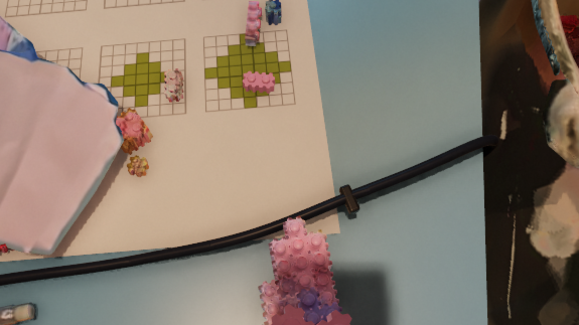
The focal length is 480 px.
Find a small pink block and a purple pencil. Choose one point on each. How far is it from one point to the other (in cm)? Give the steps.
Small pink block: at (249, 79), depth ≈ 24.6 cm
Purple pencil: at (8, 319), depth ≈ 21.3 cm
Gap in the image plane ≈ 15.5 cm
Depth gap = 24.6 - 21.3 = 3.3 cm
Straight-line distance = √(gap in the image plane² + depth gap²) = √(15.5² + 3.3²) = 15.8 cm
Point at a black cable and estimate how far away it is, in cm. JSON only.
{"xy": [250, 235], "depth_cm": 21.9}
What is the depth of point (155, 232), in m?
0.23
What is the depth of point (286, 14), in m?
0.27
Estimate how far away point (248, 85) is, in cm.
24.7
